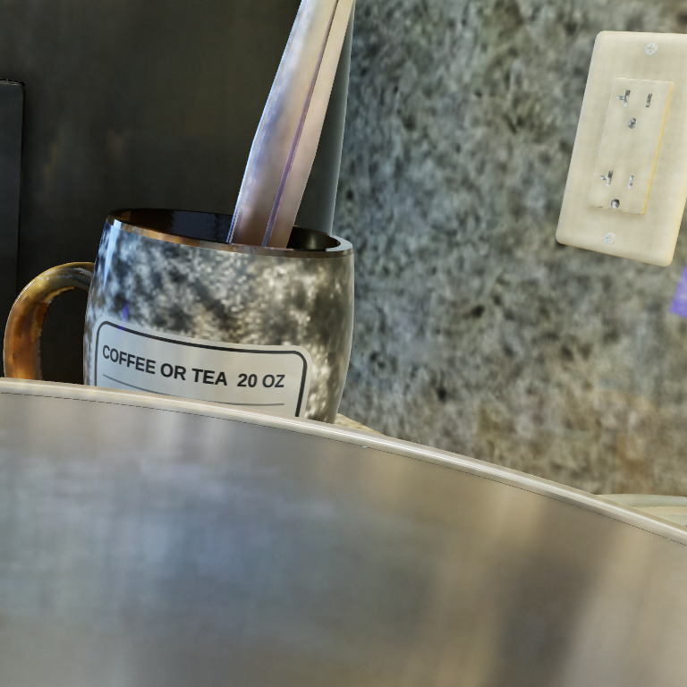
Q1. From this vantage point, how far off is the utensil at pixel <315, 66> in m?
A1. 0.303

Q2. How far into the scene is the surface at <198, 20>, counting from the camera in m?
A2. 0.422

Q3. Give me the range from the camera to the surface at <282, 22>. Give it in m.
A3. 0.449

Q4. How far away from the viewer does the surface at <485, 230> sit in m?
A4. 0.547

